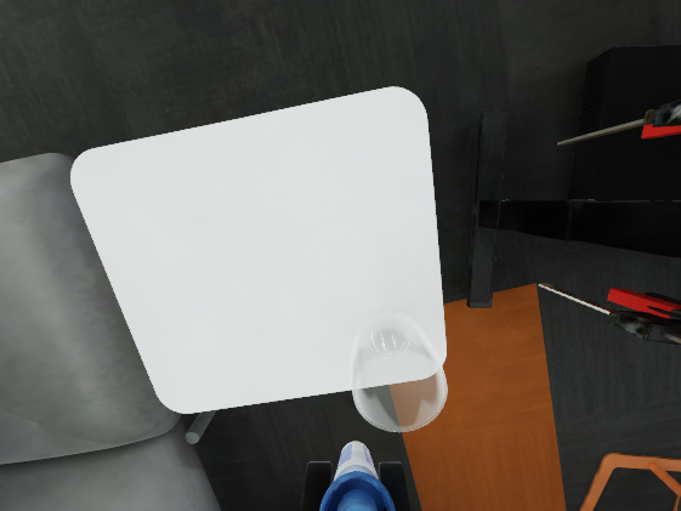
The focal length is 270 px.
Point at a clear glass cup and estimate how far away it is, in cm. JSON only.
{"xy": [399, 365], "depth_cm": 32.4}
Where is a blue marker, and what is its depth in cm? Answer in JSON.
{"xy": [358, 460], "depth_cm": 9.6}
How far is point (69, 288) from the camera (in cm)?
54.7
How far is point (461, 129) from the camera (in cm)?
87.3
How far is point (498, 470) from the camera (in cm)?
114.1
